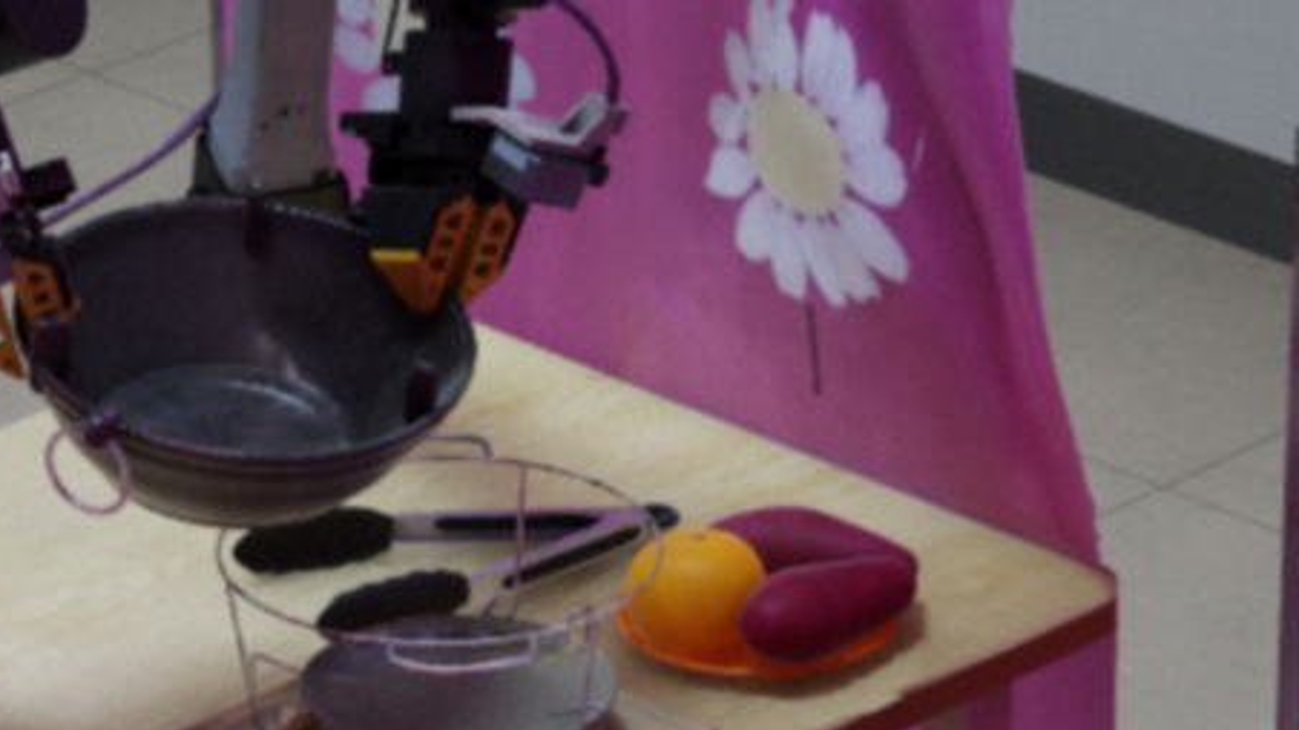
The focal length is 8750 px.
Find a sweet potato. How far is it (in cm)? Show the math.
Pixel: (823, 596)
Opposite edges: (821, 563), (834, 655)
Span in pixels = √((834 − 821)² + (655 − 563)²) = 93 px
Physical span ≈ 5.0 cm
Depth = focal length × physical span / span in pixels = 8750 × 5.0 / 93 = 470.4 cm
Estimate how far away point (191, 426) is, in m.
4.514
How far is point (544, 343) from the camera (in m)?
5.059
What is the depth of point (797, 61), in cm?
477.5
